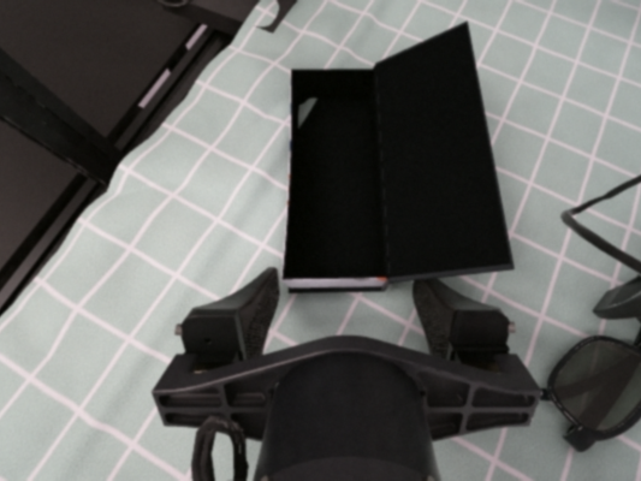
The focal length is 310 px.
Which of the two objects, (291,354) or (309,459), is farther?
(291,354)

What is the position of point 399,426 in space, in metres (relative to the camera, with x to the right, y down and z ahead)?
(0.023, 0.052, 0.086)

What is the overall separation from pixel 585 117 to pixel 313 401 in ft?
1.028

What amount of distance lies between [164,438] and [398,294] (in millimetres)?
170

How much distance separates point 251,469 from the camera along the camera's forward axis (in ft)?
0.612

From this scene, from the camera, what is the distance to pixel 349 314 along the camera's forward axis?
21.0 cm

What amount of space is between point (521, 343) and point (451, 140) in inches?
5.55

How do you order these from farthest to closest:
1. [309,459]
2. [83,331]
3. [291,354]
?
[83,331] > [291,354] > [309,459]

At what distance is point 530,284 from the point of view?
0.207 metres

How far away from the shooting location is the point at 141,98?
327 millimetres

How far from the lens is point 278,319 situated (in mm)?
212

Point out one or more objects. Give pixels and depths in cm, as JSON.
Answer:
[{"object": "black glasses case", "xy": [363, 182], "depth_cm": 23.5}]

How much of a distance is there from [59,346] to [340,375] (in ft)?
0.682

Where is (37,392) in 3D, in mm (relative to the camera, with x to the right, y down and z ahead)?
(-171, 93, 204)

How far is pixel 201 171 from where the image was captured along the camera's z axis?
245 mm

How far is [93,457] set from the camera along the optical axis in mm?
195

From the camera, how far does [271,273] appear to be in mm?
187

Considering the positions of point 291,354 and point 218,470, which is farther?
point 218,470
